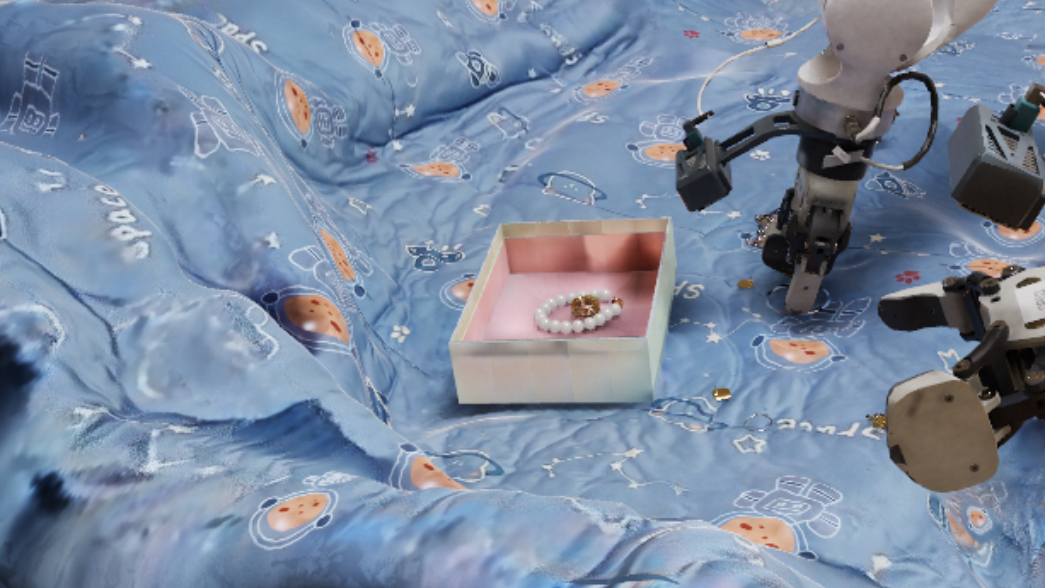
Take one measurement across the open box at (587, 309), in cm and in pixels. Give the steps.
Real size ≈ 16.9 cm
Opposite edges: (461, 311), (671, 309)
Size in pixels = √((671 - 461)² + (311 - 309)²) = 210 px
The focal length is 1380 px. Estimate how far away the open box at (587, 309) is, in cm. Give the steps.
Depth = focal length · real size / size in pixels = 1380 · 16.9 / 210 = 111.1 cm
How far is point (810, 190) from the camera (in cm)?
105.4
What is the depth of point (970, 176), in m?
0.60
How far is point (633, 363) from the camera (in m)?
1.02
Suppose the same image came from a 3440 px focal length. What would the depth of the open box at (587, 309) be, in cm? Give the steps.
Depth = focal length · real size / size in pixels = 3440 · 16.9 / 210 = 276.8 cm
